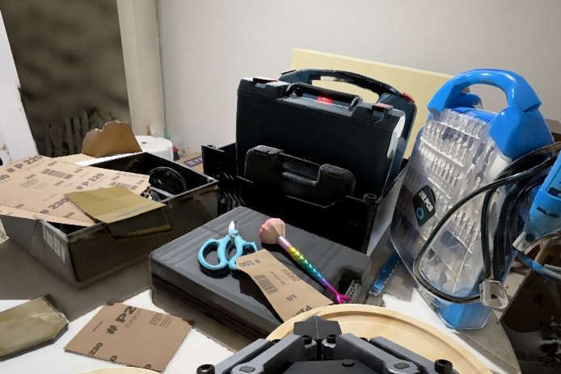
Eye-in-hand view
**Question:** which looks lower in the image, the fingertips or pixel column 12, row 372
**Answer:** pixel column 12, row 372

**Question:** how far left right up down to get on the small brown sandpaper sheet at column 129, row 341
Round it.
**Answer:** 0.23 meters left, 0.10 meters down

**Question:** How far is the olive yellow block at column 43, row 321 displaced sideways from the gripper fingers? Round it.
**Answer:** 0.34 meters left

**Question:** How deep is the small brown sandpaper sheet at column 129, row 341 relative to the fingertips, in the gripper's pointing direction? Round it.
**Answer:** 0.21 meters

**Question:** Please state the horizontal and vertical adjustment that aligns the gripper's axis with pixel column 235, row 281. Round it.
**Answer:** 0.10 meters left, 0.03 meters down

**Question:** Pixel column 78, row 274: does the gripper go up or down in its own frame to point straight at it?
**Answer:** down

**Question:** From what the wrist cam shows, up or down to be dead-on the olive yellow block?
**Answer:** down

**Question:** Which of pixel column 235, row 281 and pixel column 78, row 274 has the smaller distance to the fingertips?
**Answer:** pixel column 235, row 281

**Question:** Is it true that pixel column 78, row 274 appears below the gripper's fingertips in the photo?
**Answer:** no

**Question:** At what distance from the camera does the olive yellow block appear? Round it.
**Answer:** 0.44 meters

